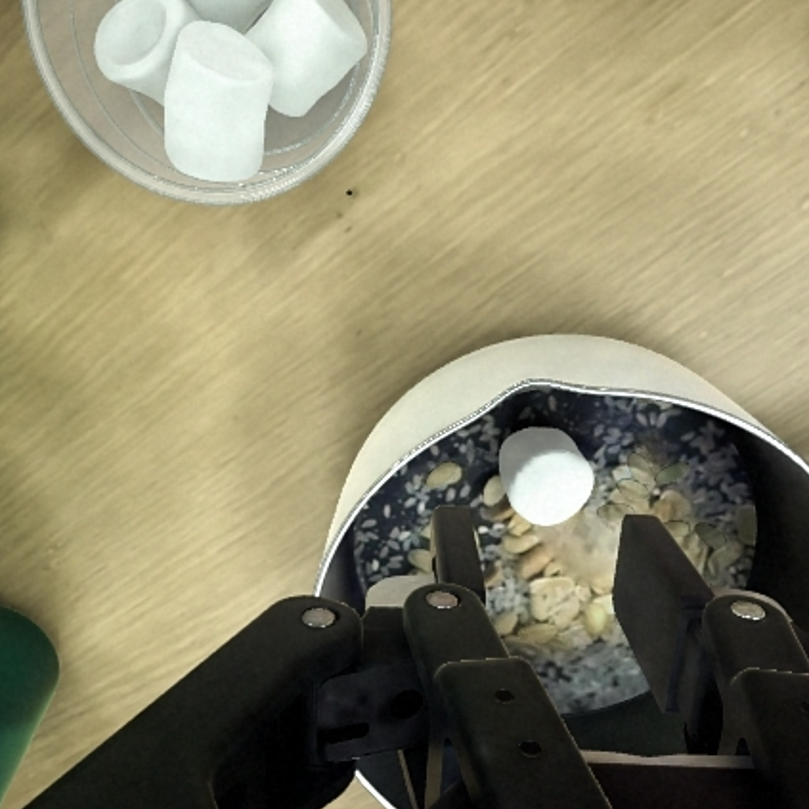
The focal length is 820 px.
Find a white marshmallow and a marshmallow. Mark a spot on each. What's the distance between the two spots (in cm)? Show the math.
White marshmallow: at (197, 96), depth ≈ 21.4 cm
Marshmallow: at (553, 488), depth ≈ 26.7 cm
Difference across the image ≈ 14.6 cm
Depth difference = 26.7 - 21.4 = 5.3 cm
Straight-line distance = √(difference across the image² + depth difference²) = √(14.6² + 5.3²) = 15.5 cm
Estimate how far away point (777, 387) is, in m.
0.291
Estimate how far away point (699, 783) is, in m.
0.090
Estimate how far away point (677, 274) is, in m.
0.279
